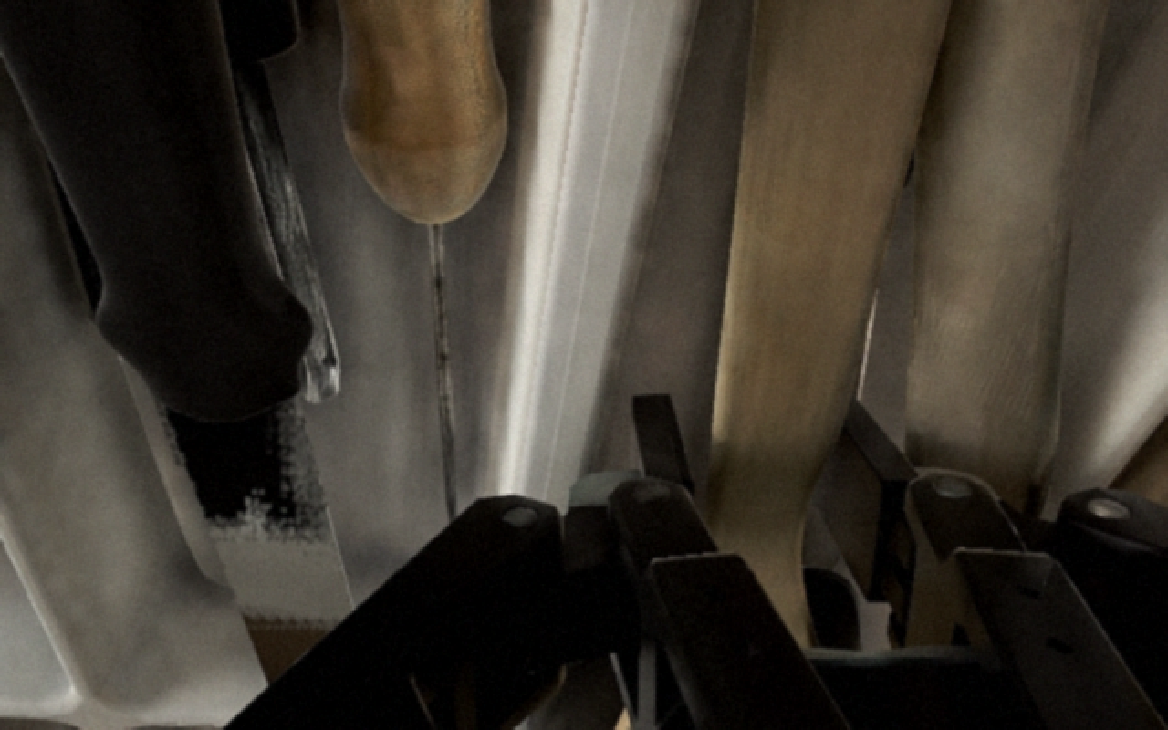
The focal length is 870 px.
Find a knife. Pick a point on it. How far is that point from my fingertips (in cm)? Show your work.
Where the fingertips would meet: pixel (741, 440), depth ~ 16.9 cm
Knife: pixel (168, 83), depth ~ 10.8 cm
Ahead = object depth - fingertip depth = 10.8 - 16.9 = -6.1 cm
Right of the fingertips ~ -8.2 cm
Down from the fingertips ~ -4.9 cm
Distance = sqrt(ahead**2 + right**2 + down**2) = sqrt((-6.1)**2 + (-8.2)**2 + (-4.9)**2) = 11.3 cm
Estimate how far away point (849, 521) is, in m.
0.146
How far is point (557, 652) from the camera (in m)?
0.119
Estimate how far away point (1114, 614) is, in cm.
11.8
